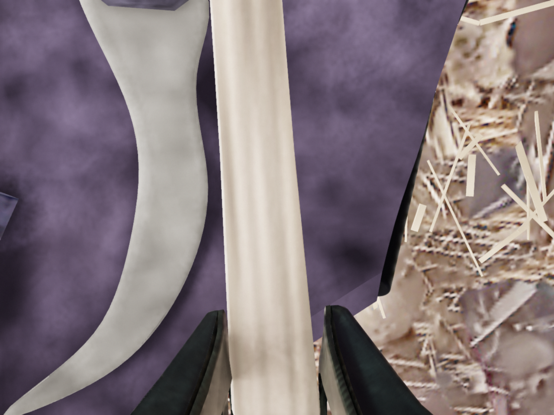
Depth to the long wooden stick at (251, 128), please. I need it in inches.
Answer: 3.2 in.
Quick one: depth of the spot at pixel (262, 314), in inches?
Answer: 3.4 in.
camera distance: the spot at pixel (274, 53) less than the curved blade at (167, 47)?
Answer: Yep.
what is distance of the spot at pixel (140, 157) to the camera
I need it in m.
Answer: 0.194 m.
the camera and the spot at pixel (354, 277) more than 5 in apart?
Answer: Yep.
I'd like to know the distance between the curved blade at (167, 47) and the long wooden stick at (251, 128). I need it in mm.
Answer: 126 mm.
